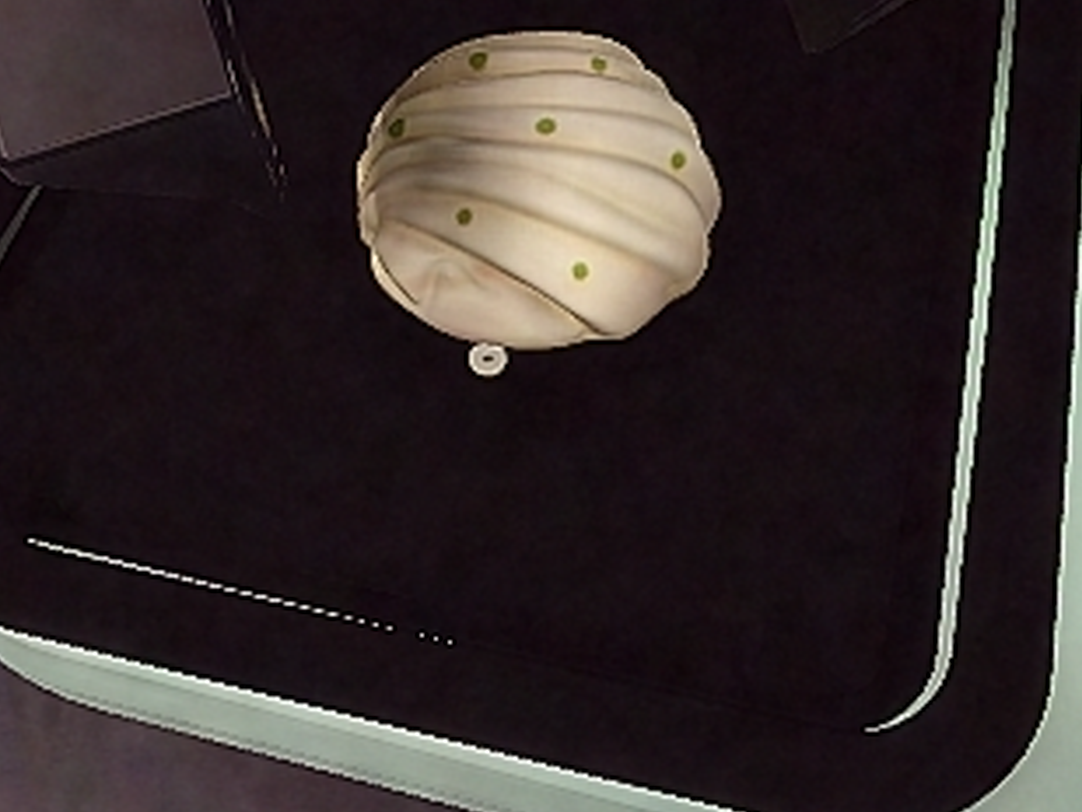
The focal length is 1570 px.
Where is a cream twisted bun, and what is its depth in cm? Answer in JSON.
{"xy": [491, 166], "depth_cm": 23.3}
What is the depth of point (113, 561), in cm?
22.5
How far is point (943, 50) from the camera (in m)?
0.28
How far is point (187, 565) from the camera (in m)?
0.23
